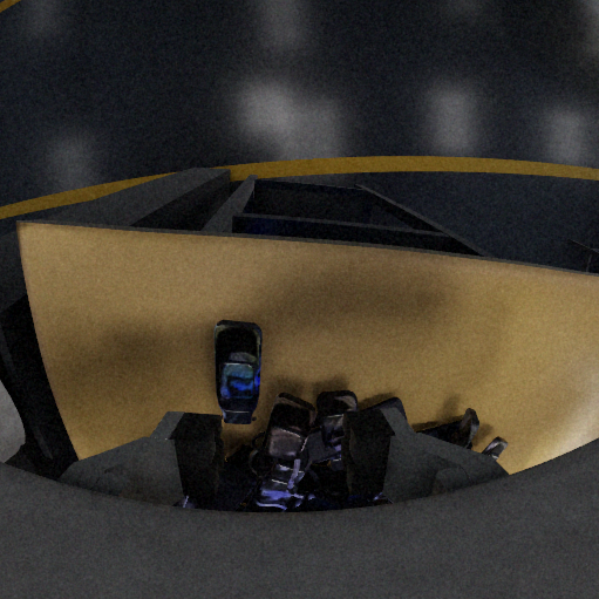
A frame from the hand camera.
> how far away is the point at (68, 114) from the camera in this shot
About 102.9cm.
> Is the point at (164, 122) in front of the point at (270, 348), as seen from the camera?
Nope.
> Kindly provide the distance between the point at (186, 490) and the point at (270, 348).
About 9.3cm.
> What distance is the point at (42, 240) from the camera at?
About 12.9cm.
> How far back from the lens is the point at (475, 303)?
About 15.9cm.
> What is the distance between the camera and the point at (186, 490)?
About 7.2cm.
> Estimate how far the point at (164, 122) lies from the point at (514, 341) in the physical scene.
About 132.6cm.
